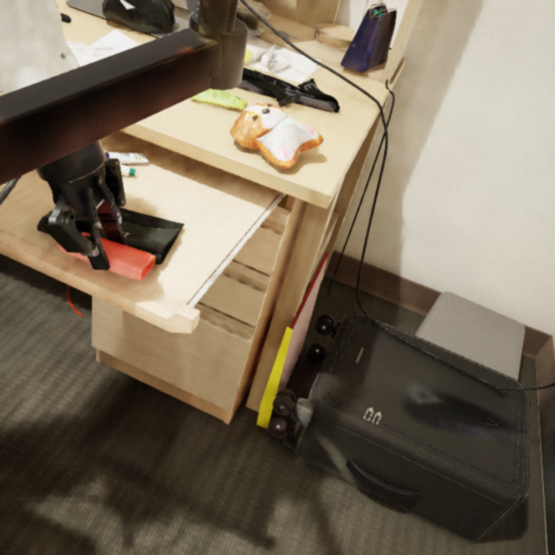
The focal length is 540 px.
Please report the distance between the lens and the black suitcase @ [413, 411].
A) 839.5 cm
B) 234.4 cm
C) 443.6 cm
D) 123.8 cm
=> D) 123.8 cm
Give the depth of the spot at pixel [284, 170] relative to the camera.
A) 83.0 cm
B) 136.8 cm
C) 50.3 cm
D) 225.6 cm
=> A) 83.0 cm
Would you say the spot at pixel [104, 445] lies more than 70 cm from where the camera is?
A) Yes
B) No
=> A) Yes
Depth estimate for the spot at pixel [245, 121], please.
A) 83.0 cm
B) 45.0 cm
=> A) 83.0 cm
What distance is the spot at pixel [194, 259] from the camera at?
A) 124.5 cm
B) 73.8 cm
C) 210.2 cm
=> B) 73.8 cm
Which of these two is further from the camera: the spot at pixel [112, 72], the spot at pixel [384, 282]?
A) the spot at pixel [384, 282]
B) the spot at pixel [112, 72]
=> A) the spot at pixel [384, 282]
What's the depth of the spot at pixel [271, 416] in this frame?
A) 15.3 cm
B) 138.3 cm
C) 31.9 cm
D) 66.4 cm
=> B) 138.3 cm
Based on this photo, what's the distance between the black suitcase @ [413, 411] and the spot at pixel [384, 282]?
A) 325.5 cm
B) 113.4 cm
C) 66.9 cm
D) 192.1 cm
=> C) 66.9 cm
